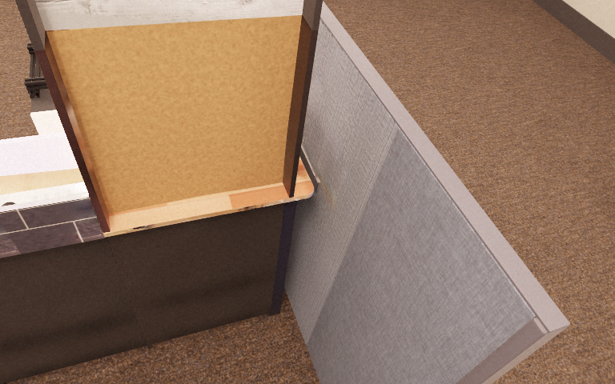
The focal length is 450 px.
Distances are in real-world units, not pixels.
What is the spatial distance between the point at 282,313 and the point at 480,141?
1.15m

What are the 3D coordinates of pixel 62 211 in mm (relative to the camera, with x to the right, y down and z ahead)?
(-380, 30, 698)

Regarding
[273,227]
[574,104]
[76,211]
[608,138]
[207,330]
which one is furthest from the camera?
[574,104]

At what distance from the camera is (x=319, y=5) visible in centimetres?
58.2

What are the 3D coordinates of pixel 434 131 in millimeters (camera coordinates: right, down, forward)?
(534, -254, 1897)

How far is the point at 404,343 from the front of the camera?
0.74 metres

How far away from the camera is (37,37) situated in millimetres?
497

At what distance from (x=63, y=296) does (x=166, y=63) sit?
1.777ft

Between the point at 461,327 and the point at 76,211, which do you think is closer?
the point at 461,327

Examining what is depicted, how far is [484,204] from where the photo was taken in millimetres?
1653

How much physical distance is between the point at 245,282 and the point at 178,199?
332 mm

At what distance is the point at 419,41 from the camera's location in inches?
93.56

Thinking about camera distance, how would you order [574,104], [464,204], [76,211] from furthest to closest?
[574,104], [76,211], [464,204]

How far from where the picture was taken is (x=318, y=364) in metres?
1.16

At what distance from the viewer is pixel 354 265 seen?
34.28 inches

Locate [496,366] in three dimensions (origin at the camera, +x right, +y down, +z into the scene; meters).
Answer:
(0.227, 0.210, 0.544)

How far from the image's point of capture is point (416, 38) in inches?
94.32

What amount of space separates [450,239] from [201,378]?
82.1cm

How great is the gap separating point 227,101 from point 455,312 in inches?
17.87

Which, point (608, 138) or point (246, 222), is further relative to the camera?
point (608, 138)

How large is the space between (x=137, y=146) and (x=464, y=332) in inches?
21.68

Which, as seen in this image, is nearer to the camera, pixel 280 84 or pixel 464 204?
pixel 464 204

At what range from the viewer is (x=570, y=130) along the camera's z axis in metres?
2.02
